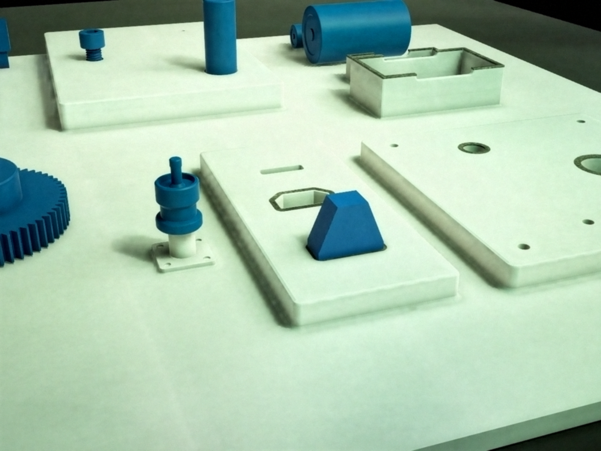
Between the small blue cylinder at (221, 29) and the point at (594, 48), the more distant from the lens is the point at (594, 48).
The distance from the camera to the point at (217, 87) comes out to 358mm.
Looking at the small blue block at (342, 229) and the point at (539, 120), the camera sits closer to the small blue block at (342, 229).
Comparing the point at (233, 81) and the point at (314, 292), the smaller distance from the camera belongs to the point at (314, 292).
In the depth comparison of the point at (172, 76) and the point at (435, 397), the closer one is the point at (435, 397).
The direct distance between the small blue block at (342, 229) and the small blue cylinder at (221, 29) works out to 185mm.
